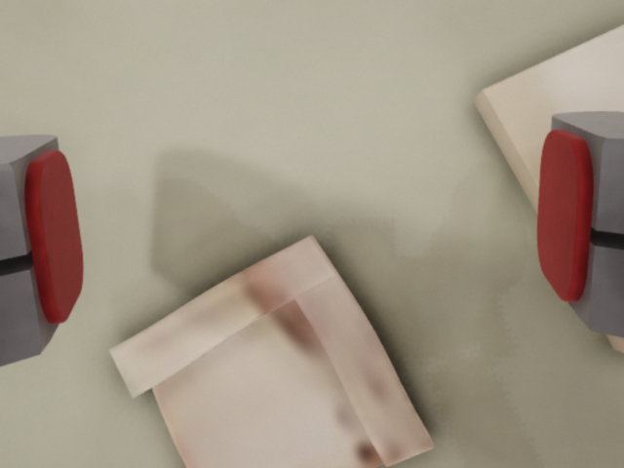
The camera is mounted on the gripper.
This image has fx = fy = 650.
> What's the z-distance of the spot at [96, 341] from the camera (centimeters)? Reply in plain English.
Measured from the camera, the spot at [96, 341] is 20.3 centimeters away.
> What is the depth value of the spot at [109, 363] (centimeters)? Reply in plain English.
The camera is separated from the spot at [109, 363] by 20.2 centimeters.
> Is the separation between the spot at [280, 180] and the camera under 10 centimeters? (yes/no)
No
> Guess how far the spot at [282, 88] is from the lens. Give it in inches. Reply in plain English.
Measured from the camera, the spot at [282, 88] is 7.8 inches away.
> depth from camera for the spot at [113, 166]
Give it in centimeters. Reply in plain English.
From the lens, the spot at [113, 166] is about 20.3 centimeters away.
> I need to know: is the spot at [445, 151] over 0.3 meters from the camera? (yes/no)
No
